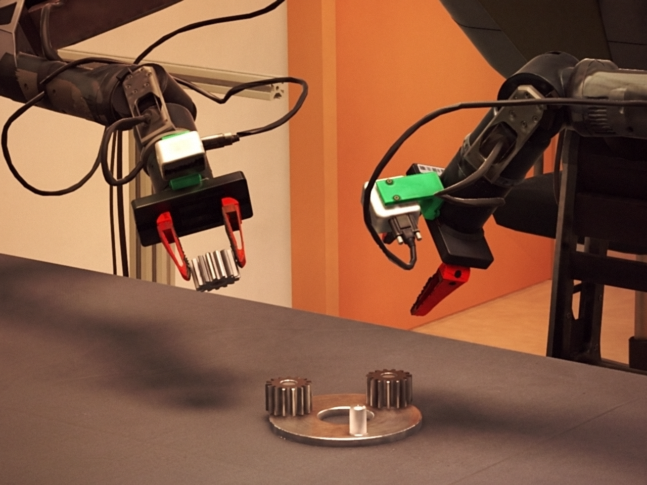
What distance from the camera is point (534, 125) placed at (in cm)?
206.4

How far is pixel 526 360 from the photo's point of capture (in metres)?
2.420

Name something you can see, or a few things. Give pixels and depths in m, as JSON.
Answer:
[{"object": "silver carrier plate", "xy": [363, 434], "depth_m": 2.167}, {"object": "planetary gear", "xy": [395, 389], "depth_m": 2.239}]

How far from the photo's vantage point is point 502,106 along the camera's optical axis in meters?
1.978

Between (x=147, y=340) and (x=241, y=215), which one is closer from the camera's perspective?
(x=241, y=215)

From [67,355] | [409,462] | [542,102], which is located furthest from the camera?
[67,355]

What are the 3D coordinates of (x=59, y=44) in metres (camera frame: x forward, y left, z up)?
(2.602, 0.278, 0.209)

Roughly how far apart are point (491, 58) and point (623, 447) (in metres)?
0.598

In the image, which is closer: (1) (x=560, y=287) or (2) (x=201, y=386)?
(2) (x=201, y=386)

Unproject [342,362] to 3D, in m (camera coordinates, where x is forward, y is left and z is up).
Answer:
(2.423, -0.019, -0.118)

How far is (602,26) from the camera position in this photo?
2460 mm

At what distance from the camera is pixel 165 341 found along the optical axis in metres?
2.506

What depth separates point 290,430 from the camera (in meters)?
2.185

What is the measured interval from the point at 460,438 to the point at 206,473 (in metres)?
0.236

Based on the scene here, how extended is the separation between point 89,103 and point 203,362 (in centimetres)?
27.8

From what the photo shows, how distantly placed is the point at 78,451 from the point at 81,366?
269 mm

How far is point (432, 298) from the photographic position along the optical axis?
2.183 metres

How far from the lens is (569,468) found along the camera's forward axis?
2.098 m
